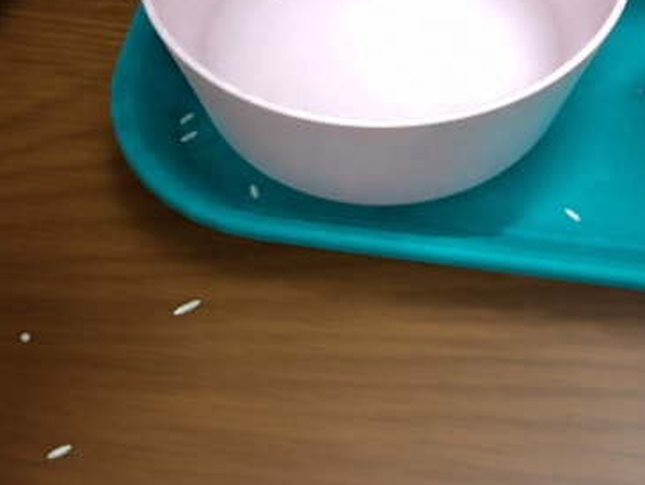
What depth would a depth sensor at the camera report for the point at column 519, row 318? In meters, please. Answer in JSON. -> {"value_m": 0.246}
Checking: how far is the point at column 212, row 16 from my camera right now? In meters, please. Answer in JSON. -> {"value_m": 0.282}
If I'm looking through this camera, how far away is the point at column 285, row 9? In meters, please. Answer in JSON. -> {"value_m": 0.296}
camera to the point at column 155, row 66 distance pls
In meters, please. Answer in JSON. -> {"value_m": 0.278}
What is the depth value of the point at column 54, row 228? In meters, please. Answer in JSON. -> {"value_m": 0.268}
